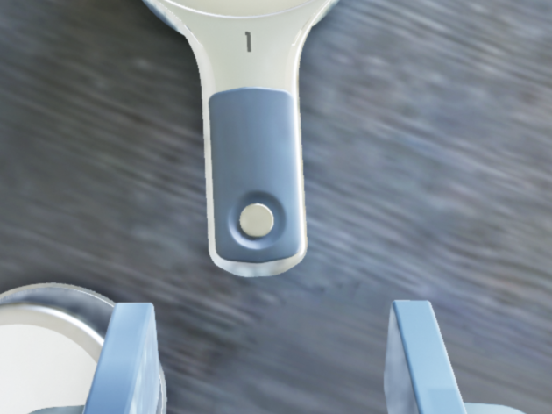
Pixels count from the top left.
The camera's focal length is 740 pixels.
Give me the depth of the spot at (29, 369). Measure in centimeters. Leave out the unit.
19.8
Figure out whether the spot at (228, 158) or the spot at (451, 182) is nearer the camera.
spot at (228, 158)
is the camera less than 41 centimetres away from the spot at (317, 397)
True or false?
True.
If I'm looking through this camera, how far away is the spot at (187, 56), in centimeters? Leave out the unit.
23.9
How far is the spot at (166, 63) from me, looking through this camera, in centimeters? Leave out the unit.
23.8
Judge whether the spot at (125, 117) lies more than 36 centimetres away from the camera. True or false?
False.
